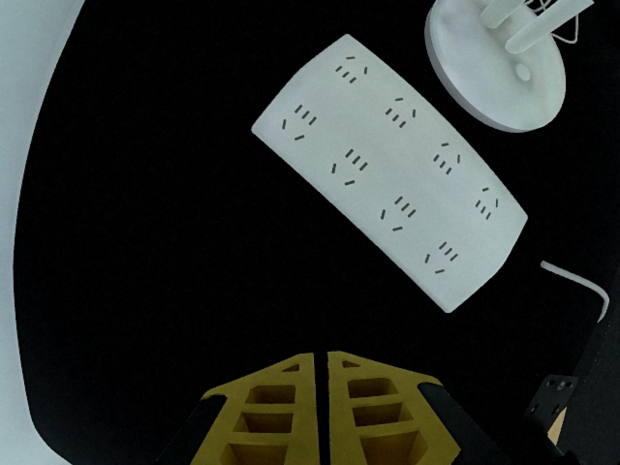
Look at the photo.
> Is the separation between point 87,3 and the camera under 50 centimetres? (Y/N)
Y
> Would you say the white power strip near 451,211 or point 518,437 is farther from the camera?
point 518,437
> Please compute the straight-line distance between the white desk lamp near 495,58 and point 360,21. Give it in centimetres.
12.1 centimetres
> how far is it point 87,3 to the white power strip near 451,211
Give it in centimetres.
42.7 centimetres
